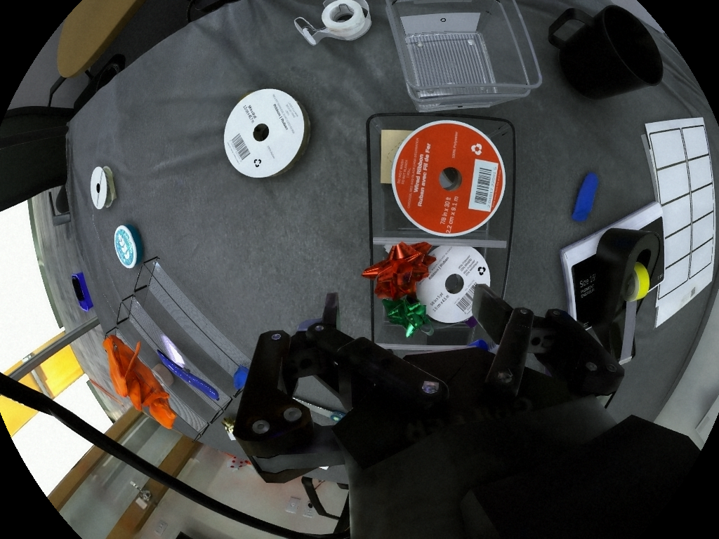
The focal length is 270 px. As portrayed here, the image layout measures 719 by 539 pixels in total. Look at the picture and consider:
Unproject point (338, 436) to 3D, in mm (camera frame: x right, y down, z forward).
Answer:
(-6, 46, 64)

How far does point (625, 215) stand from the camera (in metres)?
0.213

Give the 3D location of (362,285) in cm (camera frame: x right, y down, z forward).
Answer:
(0.4, 1.8, 29.9)

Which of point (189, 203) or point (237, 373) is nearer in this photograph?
point (189, 203)

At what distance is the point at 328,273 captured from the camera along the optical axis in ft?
0.992

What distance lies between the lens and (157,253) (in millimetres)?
351

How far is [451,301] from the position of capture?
0.255 m

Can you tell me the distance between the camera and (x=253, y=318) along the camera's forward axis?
0.351m

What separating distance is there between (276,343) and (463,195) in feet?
0.610

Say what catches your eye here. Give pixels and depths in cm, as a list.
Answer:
- black tape dispenser (616, 334): 20.3 cm
- red bow (394, 281): 22.2 cm
- black mug (581, 67): 14.0 cm
- orange-red ribbon spool (472, 191): 20.5 cm

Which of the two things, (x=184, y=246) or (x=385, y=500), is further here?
(x=184, y=246)

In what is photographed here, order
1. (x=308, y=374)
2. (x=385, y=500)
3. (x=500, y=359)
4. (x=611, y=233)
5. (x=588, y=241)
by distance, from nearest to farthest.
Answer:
(x=385, y=500), (x=500, y=359), (x=308, y=374), (x=611, y=233), (x=588, y=241)

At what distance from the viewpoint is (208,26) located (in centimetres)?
21.5

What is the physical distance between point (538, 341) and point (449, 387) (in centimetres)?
7.0

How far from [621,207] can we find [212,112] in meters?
0.531

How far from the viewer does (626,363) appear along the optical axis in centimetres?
27.2

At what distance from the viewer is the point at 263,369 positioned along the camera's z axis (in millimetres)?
85

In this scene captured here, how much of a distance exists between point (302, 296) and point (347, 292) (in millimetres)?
61
